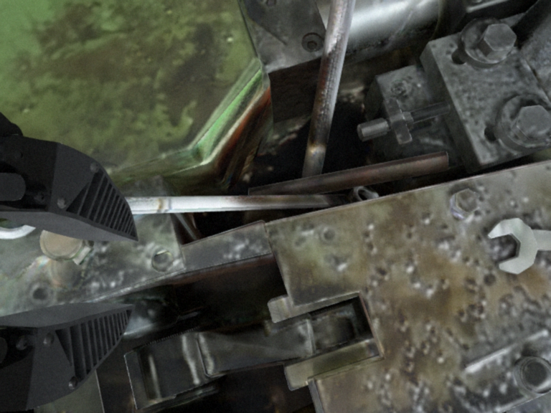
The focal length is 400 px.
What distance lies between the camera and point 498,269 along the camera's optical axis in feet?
0.889

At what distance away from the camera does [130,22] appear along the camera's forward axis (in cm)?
28.2

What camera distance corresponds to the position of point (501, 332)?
263mm

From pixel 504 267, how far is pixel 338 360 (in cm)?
12.7

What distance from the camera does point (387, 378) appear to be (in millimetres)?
260

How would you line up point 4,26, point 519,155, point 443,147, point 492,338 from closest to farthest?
point 492,338 < point 4,26 < point 519,155 < point 443,147

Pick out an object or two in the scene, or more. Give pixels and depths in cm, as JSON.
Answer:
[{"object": "grey steel ring spanner", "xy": [166, 203], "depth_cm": 27.7}, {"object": "long metal rod", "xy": [334, 30], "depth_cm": 28.6}, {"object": "rusty metal rod", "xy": [430, 165], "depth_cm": 32.6}, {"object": "open-end wrench", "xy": [526, 238], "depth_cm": 26.7}]

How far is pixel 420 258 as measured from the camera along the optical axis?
0.274 m

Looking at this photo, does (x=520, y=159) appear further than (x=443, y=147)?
Yes

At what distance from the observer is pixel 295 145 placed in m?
0.405

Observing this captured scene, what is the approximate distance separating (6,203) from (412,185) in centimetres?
32.7

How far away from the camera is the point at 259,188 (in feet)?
1.167

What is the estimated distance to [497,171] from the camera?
0.285 metres

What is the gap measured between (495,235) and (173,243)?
21.8cm

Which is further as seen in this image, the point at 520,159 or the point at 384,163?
the point at 520,159

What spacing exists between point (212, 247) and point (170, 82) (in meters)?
0.116

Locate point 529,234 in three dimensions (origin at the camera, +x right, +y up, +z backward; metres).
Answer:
(0.168, -0.018, -0.267)

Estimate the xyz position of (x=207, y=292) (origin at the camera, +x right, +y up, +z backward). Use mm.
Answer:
(-64, -81, -379)
